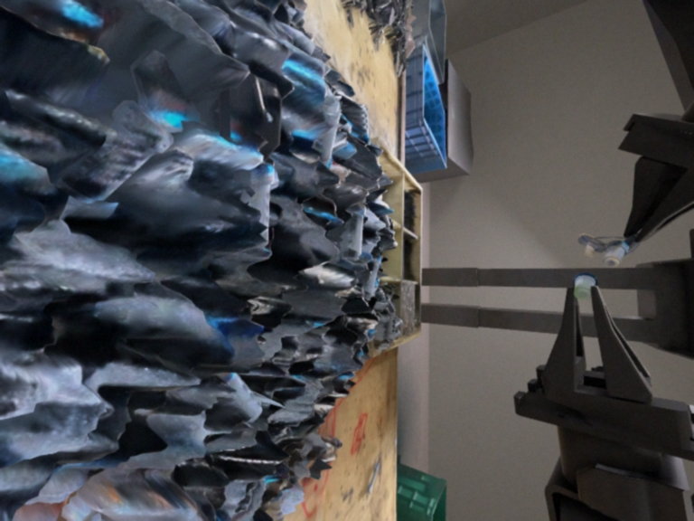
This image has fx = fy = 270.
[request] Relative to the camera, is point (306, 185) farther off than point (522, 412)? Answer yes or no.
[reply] No.
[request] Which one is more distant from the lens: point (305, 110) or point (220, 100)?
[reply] Point (305, 110).
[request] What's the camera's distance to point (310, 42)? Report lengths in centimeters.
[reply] 12.4 cm.
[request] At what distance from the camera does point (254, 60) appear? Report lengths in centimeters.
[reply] 9.4 cm.
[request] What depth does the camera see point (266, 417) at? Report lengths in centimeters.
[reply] 15.2 cm.
